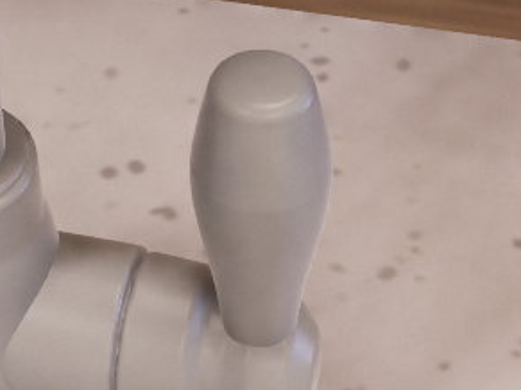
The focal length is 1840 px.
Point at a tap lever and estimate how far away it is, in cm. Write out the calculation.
Location: (255, 145)
Endpoints: (191, 198), (329, 198)
Apparent span = 329 − 191 = 138 px
True span ≈ 2.1 cm
Distance from the camera = focal length × true span ÷ apparent span = 1840 × 2.1 ÷ 138 = 28.0 cm
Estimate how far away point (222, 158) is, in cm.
27.3
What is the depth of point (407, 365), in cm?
35.5
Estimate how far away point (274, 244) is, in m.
0.280
